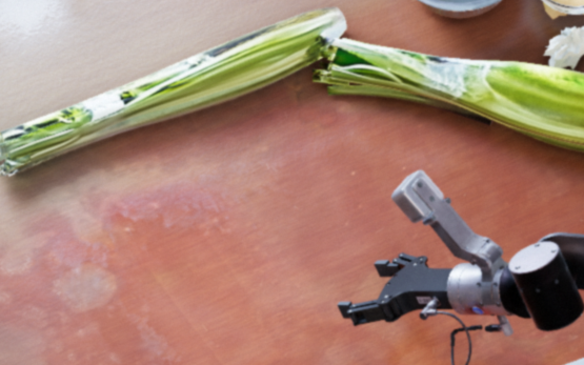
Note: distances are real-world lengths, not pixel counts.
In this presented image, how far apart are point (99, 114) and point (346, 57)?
0.291m

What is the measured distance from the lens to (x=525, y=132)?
182.04 inches

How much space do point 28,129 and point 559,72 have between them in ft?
1.992

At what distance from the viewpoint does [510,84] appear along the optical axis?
4.594 metres

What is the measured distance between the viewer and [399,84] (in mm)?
4633

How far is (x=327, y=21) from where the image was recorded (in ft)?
15.269

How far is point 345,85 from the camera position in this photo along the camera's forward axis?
466.4 cm

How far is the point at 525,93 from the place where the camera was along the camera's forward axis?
180.57 inches

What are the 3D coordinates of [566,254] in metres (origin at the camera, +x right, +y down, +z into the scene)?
(0.295, 0.077, 4.351)

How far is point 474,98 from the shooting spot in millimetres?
4603

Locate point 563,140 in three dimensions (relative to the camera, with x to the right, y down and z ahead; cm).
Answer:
(30.9, -4.8, 460.3)

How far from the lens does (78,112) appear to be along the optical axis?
462.5cm

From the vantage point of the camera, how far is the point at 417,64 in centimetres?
462.4

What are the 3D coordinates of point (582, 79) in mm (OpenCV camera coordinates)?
(329, -117, 4587)
